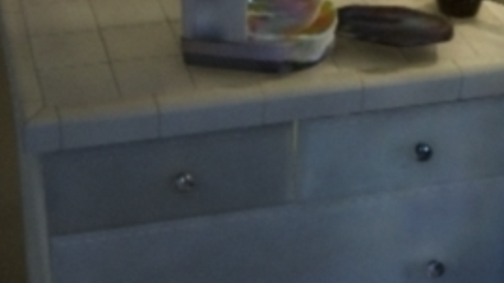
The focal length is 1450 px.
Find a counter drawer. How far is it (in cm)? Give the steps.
Position in the image: (72, 178)
Edges: (45, 195), (293, 162)
Span in pixels = √((293 − 45)² + (195 − 162)²) = 250 px
Physical span ≈ 37.5 cm
Depth = focal length × physical span ÷ span in pixels = 1450 × 37.5 ÷ 250 = 217.5 cm
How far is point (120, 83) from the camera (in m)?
2.14
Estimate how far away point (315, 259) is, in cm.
230.4
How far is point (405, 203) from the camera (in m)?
2.30
